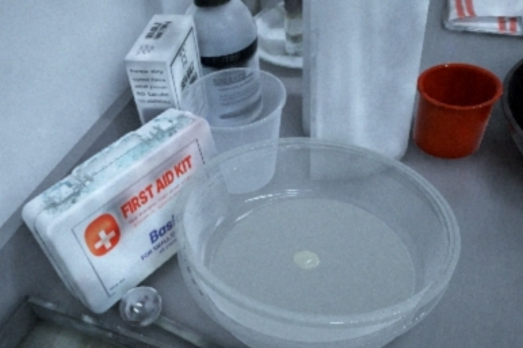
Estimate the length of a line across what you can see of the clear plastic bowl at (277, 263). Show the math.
Real size ≈ 25.0 cm
Edge pixels: (176, 239), (460, 239)
Size in pixels = 460 - 176 = 284 px
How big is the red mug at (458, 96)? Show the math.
Real size ≈ 11.4 cm
Edge pixels: (454, 158), (461, 63)
Size in pixels = √((461 - 454)² + (158 - 63)²) = 95 px
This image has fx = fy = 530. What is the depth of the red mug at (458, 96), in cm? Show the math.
Depth = focal length · real size / size in pixels = 530 · 11.4 / 95 = 63.6 cm
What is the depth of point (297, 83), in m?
0.788
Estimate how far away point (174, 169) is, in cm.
53.2
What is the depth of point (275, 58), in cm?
80.6
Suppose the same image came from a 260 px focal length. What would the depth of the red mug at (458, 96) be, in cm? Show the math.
Depth = focal length · real size / size in pixels = 260 · 11.4 / 95 = 31.2 cm
